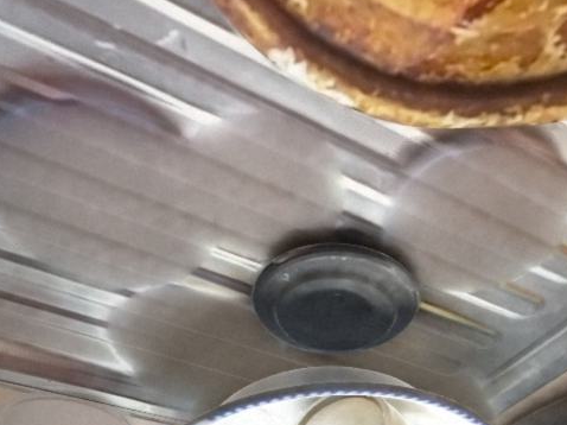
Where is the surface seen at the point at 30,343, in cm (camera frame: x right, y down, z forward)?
(-15.7, 8.1, 28.2)

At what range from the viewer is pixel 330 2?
6.11 inches

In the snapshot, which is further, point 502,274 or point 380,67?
point 502,274

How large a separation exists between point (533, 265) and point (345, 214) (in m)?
0.103

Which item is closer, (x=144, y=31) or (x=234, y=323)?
(x=144, y=31)

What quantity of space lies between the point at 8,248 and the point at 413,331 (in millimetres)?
226

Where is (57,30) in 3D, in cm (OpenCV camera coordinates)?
(-8.0, -6.5, 16.7)

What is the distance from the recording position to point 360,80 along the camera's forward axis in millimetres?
167

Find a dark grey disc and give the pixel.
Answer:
[375,285]

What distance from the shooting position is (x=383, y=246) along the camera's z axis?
0.223 metres

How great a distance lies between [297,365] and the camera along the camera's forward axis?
0.289 meters

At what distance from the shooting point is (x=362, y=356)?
282mm

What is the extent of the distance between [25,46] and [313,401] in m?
0.245

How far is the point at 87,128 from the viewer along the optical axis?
19.0 centimetres

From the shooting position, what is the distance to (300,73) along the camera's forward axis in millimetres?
166

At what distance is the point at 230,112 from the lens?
7.23 inches

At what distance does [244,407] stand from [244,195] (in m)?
0.103

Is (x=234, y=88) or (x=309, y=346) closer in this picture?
(x=234, y=88)
